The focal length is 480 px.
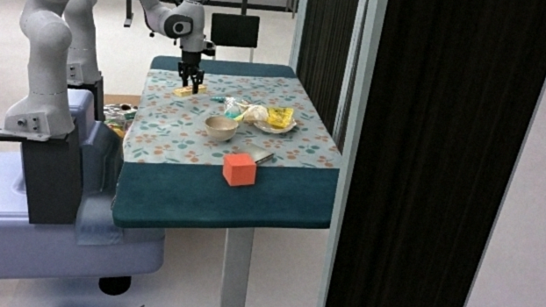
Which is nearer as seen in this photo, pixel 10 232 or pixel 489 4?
pixel 489 4

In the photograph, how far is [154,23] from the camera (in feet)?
5.546

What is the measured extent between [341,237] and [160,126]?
777 mm

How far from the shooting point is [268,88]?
221.7 centimetres

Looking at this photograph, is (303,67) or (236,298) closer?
(236,298)

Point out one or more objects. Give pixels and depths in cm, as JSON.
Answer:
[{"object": "chair", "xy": [247, 27], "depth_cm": 304.5}, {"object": "yellow snack bag", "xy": [283, 117], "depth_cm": 182.3}, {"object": "salmon-pink cube", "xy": [234, 170], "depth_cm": 140.6}, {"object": "beige bowl", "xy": [219, 123], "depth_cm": 173.2}]

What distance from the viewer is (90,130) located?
6.184 feet

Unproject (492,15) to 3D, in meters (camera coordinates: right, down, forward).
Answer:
(0.520, -0.327, 1.119)

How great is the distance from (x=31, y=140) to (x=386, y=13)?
3.746 ft

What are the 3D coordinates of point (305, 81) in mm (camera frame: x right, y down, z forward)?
(182, -400, 2641)

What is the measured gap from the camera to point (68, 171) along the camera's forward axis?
1.602 meters

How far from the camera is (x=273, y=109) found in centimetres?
185.5

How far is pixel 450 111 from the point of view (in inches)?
48.16

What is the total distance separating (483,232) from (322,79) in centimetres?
122.0

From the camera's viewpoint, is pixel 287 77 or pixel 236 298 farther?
pixel 287 77

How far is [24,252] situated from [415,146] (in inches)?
54.59

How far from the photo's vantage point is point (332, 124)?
239.6cm

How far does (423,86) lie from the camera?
3.819 ft
